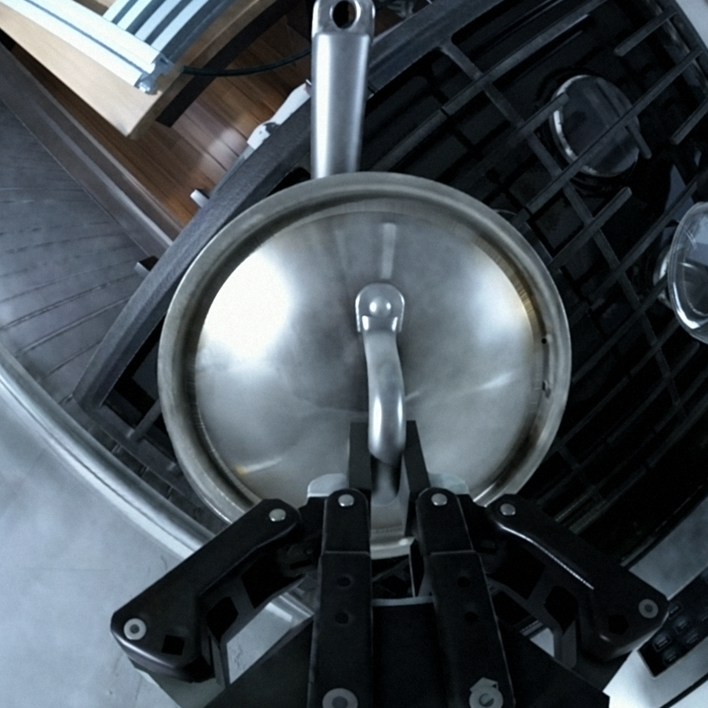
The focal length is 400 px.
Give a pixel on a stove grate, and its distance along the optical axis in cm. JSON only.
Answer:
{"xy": [469, 0], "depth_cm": 22.7}

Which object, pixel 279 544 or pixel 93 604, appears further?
pixel 93 604

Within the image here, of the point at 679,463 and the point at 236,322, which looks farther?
the point at 679,463

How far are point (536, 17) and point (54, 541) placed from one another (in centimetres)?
68.3

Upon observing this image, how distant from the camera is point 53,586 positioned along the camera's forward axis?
0.796ft

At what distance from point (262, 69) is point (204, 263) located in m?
0.32

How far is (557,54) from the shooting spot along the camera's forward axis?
0.964 feet

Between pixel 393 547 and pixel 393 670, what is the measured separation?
15.2 centimetres

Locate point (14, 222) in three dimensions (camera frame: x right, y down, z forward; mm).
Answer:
(-600, -238, 507)

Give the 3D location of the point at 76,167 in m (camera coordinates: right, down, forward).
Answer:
(-0.769, -0.524, 0.845)

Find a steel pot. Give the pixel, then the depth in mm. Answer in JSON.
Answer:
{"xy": [333, 65], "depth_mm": 156}

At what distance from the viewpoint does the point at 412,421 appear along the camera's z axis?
0.474ft

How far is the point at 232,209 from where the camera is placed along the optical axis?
0.28 metres

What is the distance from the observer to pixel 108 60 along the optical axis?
0.24m

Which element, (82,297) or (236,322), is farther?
(82,297)

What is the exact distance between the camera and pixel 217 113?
1.04 meters

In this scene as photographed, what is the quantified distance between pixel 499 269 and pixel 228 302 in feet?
0.39

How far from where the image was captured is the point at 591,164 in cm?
30.7

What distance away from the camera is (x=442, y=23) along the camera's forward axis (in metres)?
0.23
